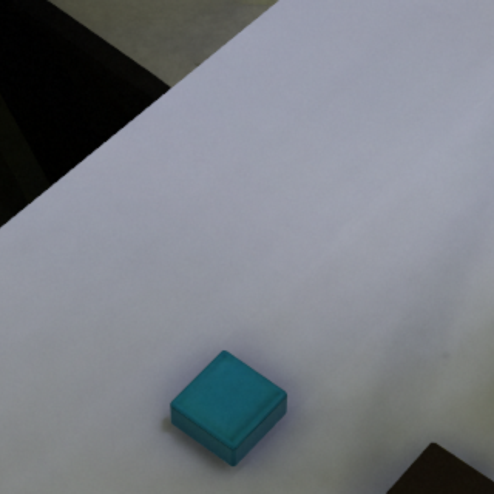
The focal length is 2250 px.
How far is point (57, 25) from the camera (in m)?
1.38
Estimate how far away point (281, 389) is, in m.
0.77
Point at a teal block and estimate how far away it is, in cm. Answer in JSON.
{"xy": [215, 405], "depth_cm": 76.8}
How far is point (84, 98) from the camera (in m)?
1.39
